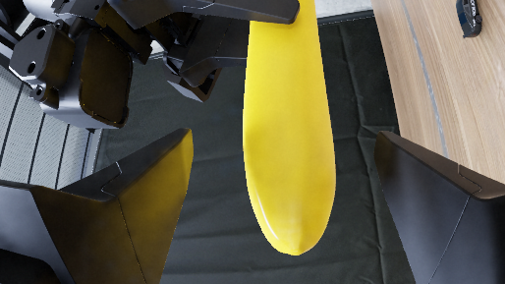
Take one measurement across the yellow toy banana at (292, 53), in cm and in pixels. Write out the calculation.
True size ≈ 3.3 cm
Endpoints: (247, 58), (320, 51)
Size in the image = √((320 - 247)² + (58 - 51)²) = 73 px
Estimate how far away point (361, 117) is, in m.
0.812
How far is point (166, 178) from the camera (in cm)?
8.4
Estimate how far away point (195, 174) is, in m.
0.806
